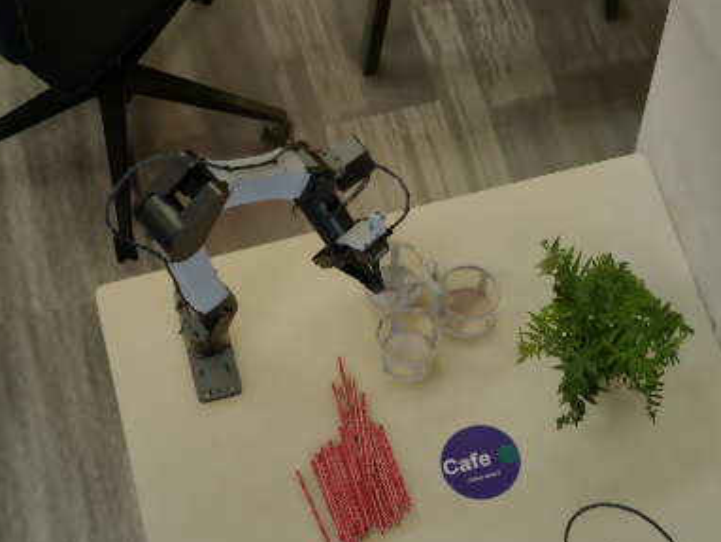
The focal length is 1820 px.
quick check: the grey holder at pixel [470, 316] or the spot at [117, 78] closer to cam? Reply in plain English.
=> When the grey holder at pixel [470, 316] and the spot at [117, 78] are compared by distance to the camera, the closer is the grey holder at pixel [470, 316].
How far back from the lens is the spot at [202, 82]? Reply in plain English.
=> The camera sees the spot at [202, 82] at a depth of 3.9m.
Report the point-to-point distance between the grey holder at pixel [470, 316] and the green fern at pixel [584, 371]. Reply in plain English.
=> The straight-line distance between the grey holder at pixel [470, 316] and the green fern at pixel [584, 371] is 0.2m.
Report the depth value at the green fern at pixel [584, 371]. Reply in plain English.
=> Seen from the camera, the green fern at pixel [584, 371] lies at a depth of 2.6m.
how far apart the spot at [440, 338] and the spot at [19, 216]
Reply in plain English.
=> The real-world distance between the spot at [440, 338] and the spot at [19, 216] is approximately 1.3m.
